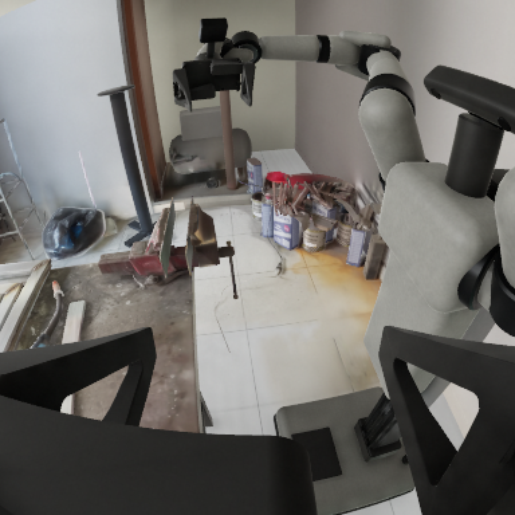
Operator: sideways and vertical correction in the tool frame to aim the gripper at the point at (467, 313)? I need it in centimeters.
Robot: Right: 28.2 cm and down: 11.5 cm.
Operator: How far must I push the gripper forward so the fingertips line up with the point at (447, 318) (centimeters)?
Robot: 22.6 cm.
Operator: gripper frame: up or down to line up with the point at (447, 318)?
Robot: Down.
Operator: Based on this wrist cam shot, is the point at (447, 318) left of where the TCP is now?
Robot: No.
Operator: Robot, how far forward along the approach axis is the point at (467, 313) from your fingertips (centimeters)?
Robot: 22.9 cm.
